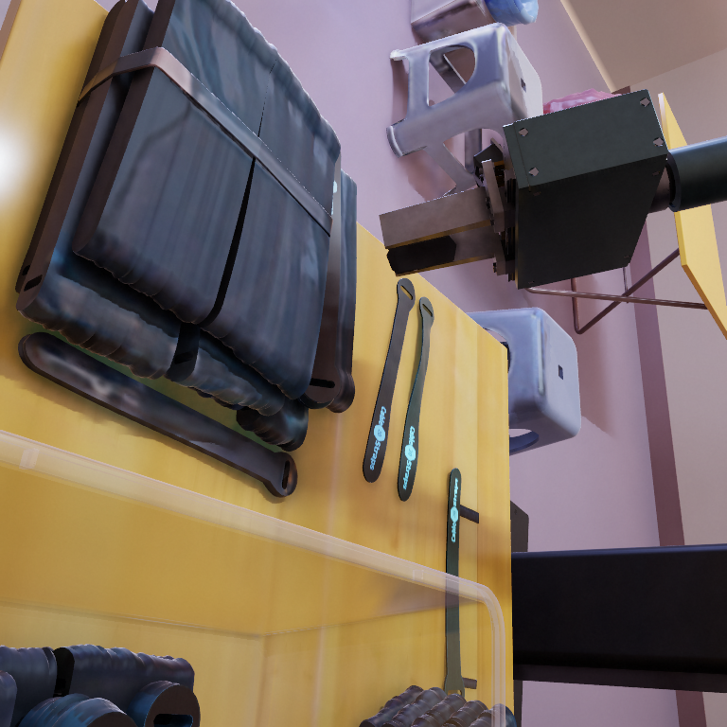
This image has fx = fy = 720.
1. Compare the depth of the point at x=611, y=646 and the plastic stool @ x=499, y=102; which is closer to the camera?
The point at x=611, y=646.
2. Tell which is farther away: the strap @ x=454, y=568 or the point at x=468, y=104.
The point at x=468, y=104.
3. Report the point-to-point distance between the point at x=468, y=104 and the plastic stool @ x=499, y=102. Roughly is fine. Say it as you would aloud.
Seven centimetres.
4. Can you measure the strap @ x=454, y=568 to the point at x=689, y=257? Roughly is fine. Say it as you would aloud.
One hundred sixty-seven centimetres.
